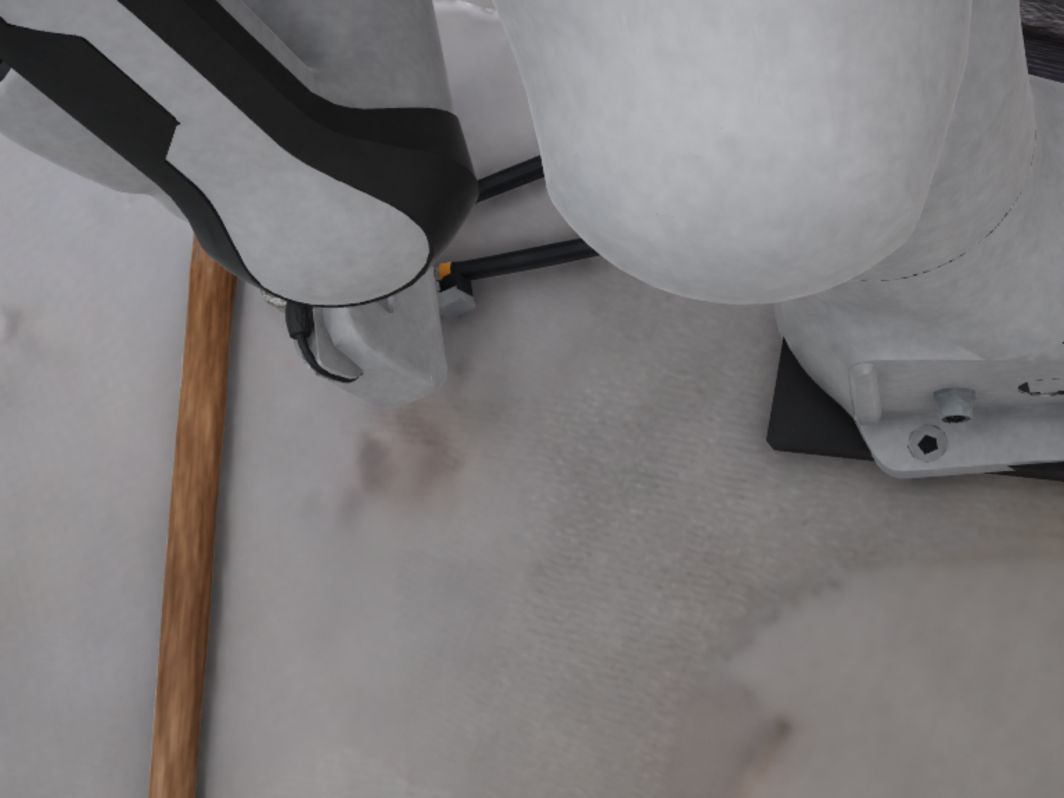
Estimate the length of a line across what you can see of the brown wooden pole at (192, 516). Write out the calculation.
Physical size ≈ 2.3 cm
Edges: (169, 515), (215, 518)
Apparent size = sqrt((215 - 169)^2 + (518 - 515)^2) = 46 px
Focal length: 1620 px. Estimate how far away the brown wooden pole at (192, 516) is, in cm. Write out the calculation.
Distance from the camera = focal length * physical size / apparent size = 1620 * 2.3 / 46 = 81.0 cm
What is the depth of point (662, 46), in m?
0.362
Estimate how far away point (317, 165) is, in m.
0.528
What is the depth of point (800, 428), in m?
0.727
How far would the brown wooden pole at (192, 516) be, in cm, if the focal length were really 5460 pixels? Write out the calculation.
Distance from the camera = focal length * physical size / apparent size = 5460 * 2.3 / 46 = 273.0 cm
